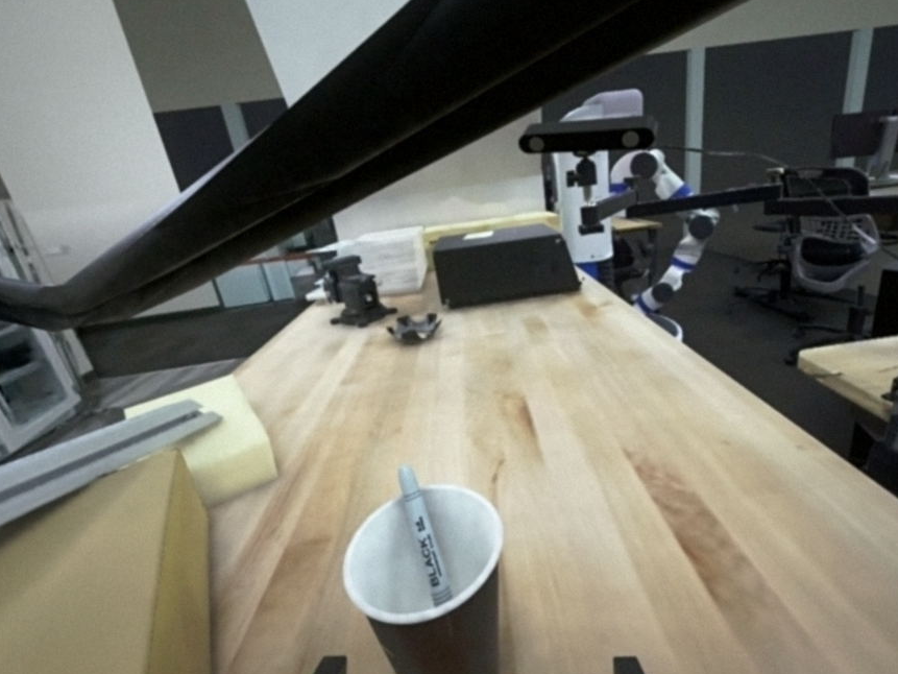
In gripper coordinates, the offset from the fingertips to the silver metal rail at 112,442 is 35.0 centimetres to the left, 3.0 centimetres up and 23.4 centimetres forward.
The fingertips would draw even with pixel 172,598 after a forward move of 12.1 centimetres.
The left/right gap between the gripper fingers and pixel 172,598 measures 19.8 centimetres to the left.
The z-distance from the camera to the marker pen is 25.0 centimetres.
